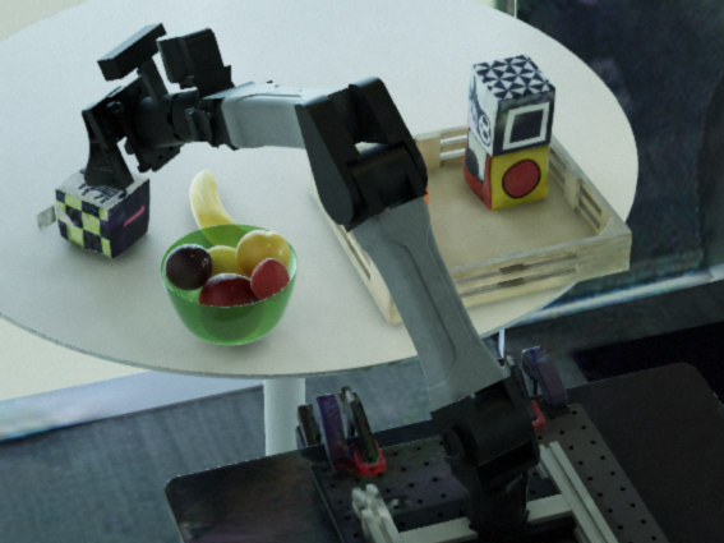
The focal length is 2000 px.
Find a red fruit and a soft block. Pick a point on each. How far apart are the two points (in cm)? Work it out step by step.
Red fruit: pixel (270, 282), depth ≈ 215.3 cm
Soft block: pixel (127, 211), depth ≈ 230.9 cm
Gap in the image plane ≈ 20.0 cm
Depth gap = 230.9 − 215.3 = 15.6 cm
Distance = √(gap in the image plane² + depth gap²) = √(20.0² + 15.6²) = 25.4 cm
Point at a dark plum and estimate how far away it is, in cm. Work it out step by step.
Location: (194, 261)
Opposite edges: (165, 267), (213, 267)
Span in the image = 213 − 165 = 48 px
Physical span ≈ 5.2 cm
Distance = focal length × physical span / span in the image = 2000 × 5.2 / 48 = 216.7 cm
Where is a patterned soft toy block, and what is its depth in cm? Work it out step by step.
Location: (508, 119)
Opposite edges: (502, 59), (520, 150)
Span in the image = √((520 − 502)² + (150 − 59)²) = 93 px
Physical span ≈ 11.2 cm
Distance = focal length × physical span / span in the image = 2000 × 11.2 / 93 = 240.9 cm
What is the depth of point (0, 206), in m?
2.41
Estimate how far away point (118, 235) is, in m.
2.31
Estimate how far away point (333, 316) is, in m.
2.27
